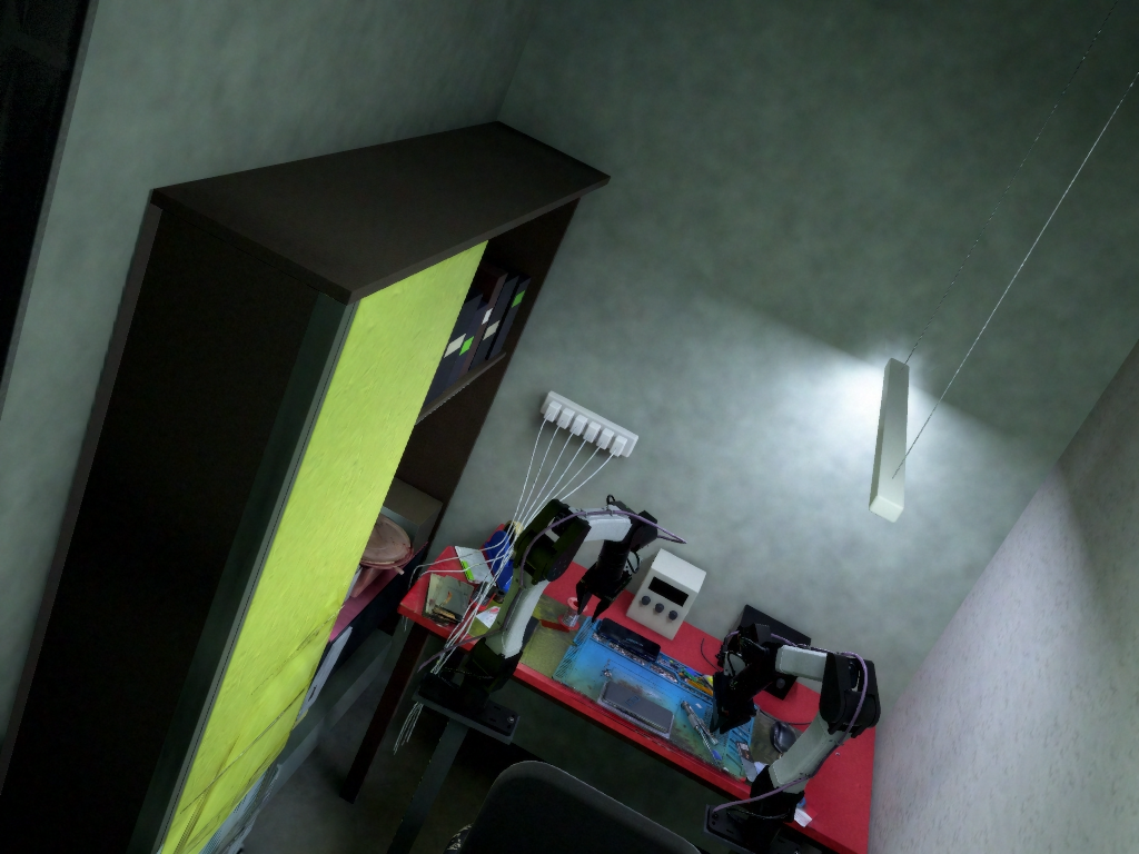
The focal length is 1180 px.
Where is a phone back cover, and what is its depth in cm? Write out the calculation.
Pixel: (617, 697)
Edges: (606, 689), (670, 721)
Size in the image = √((670 − 606)² + (721 − 689)²) = 72 px
Real size ≈ 15.4 cm
Depth = focal length × real size / size in the image = 1180 × 15.4 / 72 = 252.4 cm
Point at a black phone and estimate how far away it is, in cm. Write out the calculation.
Pixel: (620, 636)
Edges: (600, 624), (658, 654)
Size in the image = √((658 − 600)² + (654 − 624)²) = 65 px
Real size ≈ 15.0 cm
Depth = focal length × real size / size in the image = 1180 × 15.0 / 65 = 272.3 cm
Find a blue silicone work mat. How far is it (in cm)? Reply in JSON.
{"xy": [588, 655], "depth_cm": 265.7}
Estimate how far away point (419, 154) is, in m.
2.175
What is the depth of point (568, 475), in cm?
294.6
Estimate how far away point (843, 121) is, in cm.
251.3
